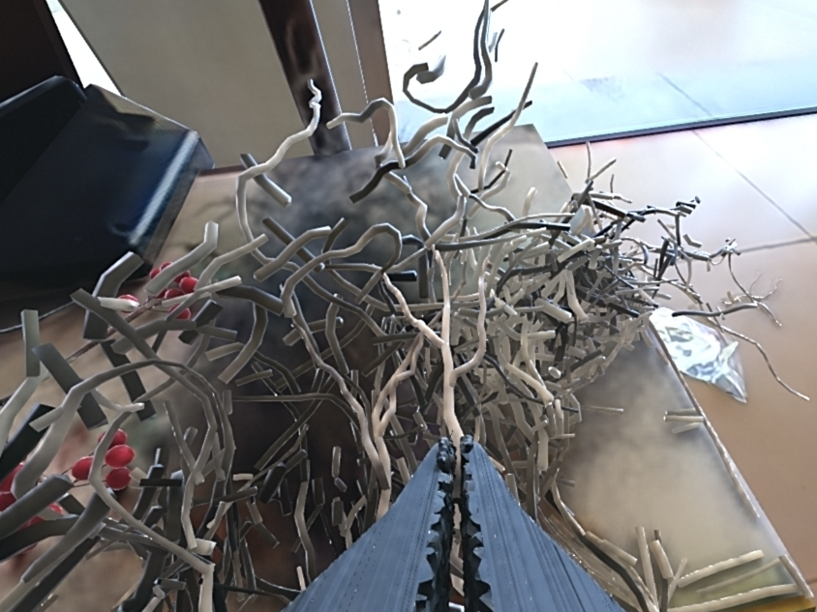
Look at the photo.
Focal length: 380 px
1. Checking alignment with the beige twig at (x=382, y=451): does the arm go left or right?
left
